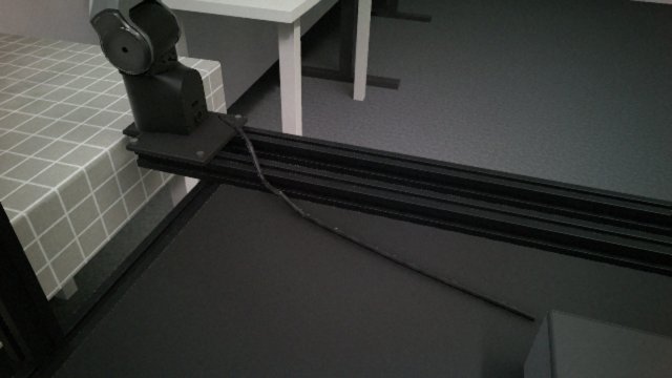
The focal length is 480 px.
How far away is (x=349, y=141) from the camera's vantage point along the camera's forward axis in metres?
2.117

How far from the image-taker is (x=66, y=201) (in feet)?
1.897

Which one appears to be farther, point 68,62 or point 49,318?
point 68,62

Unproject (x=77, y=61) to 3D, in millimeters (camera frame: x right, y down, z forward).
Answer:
(-476, -235, 877)

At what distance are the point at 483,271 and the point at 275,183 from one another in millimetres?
262

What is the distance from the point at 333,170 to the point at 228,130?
0.152 meters

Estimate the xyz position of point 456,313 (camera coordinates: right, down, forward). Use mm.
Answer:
(111, 115, 441)

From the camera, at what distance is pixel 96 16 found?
538 mm

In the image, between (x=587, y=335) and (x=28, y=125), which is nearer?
(x=587, y=335)

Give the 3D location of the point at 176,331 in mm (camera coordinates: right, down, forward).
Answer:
(-139, 124, 417)

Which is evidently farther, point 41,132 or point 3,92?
point 3,92

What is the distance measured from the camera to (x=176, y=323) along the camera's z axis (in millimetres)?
423

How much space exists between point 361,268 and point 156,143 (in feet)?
1.040

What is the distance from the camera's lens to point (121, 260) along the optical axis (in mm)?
1479

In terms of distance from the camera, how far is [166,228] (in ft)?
1.774

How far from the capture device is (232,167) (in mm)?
586

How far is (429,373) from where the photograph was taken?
15.37 inches

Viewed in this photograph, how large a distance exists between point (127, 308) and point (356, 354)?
21.3 centimetres

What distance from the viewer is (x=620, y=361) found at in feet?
1.062

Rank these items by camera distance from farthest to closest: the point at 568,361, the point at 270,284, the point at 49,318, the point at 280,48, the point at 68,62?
the point at 280,48
the point at 68,62
the point at 270,284
the point at 49,318
the point at 568,361

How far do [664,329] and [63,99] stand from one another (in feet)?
2.744

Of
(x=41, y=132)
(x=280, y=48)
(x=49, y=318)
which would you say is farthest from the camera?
(x=280, y=48)

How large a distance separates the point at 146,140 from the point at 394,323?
15.63 inches
